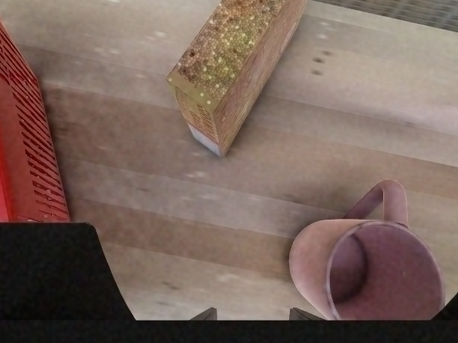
The point at (23, 151) is the target. How far do I shift sideways and vertically to align? (in cm) Leave out the unit. Positive means right and up.

(-15.0, 3.7)

How far must you still advance to be level with the pink cup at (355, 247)? (in cm) Leave out the unit.

13.6

what's the side-to-side gap from the fingers to the pink cup
(in cm) Leave out the unit. Positive means right.

10.2

Are you pointing at the point at (424, 259) closely enough that the miss is under 4.8 cm?

Nope.

From the wrist camera, does the point at (430, 309) show up left or right of the gripper?

right

Say the depth of the point at (430, 309). (in cm) Leave out the unit.

18.9

